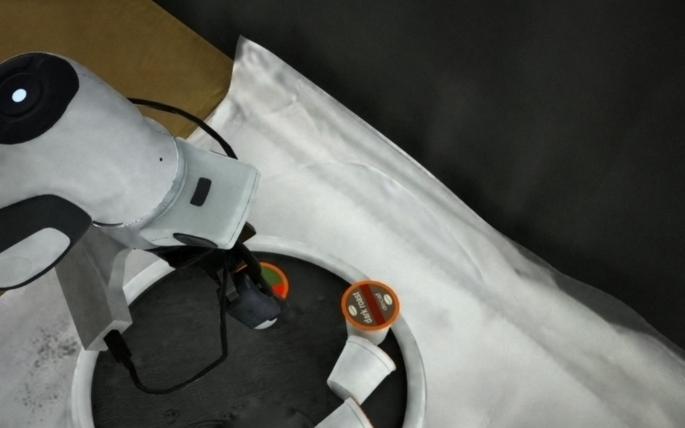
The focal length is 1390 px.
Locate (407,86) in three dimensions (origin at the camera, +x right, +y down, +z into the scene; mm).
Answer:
(67, -133, 1455)

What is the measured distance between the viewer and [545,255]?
1.454 metres

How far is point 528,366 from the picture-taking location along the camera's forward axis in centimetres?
142.8

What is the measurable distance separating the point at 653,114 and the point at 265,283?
14.58 inches

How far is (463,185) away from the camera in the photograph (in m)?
1.485

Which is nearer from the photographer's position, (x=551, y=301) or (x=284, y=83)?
(x=551, y=301)

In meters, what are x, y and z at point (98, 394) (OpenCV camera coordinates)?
(-0.208, 0.154, 1.191)

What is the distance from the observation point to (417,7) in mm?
1358

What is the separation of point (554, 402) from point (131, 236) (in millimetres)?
569

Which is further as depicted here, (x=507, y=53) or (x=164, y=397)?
(x=507, y=53)

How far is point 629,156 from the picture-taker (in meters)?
1.265

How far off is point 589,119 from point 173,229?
452 mm

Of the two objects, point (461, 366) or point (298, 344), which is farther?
point (461, 366)

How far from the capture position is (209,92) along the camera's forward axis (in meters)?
1.612

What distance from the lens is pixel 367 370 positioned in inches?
46.20

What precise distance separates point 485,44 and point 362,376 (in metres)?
0.349

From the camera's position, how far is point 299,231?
150.7 cm
